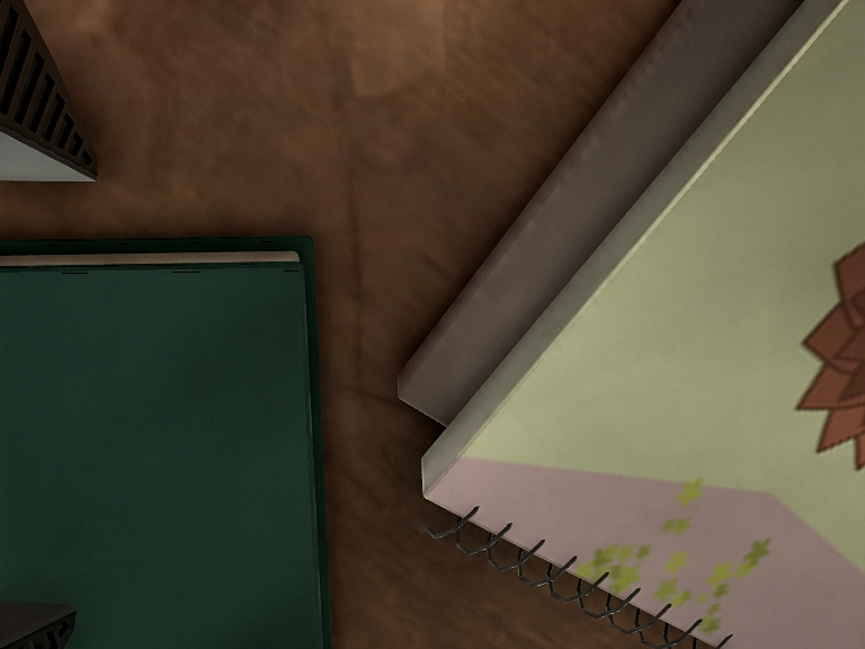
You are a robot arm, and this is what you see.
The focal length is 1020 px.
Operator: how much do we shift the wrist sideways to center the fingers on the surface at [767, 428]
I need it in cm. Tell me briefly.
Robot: Something like 14.2 centimetres to the right.
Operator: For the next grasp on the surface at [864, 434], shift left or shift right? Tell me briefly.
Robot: Easy: right.
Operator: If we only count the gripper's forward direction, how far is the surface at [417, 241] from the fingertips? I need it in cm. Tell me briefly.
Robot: Looks like 1.7 centimetres.
